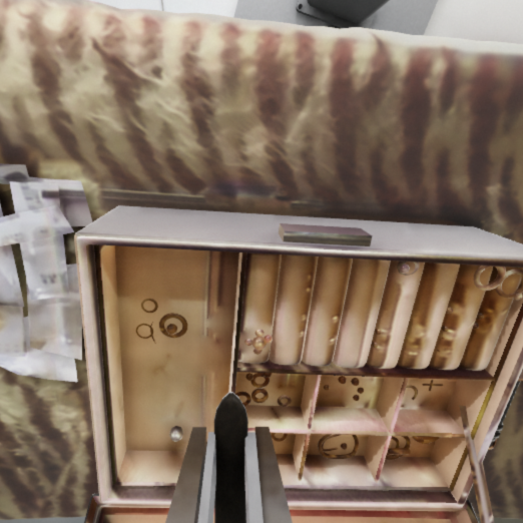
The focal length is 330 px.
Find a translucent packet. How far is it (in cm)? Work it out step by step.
Location: (43, 273)
Endpoints: (41, 239), (52, 298)
Apparent size = sqrt((52 - 41)**2 + (298 - 239)**2) = 60 px
Physical size ~ 3.5 cm
Distance = focal length * physical size / apparent size = 330 * 3.5 / 60 = 19.2 cm
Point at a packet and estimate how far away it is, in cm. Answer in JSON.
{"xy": [73, 193], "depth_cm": 16.9}
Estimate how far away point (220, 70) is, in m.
0.15
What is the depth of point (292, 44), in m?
0.15
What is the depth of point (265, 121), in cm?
16.1
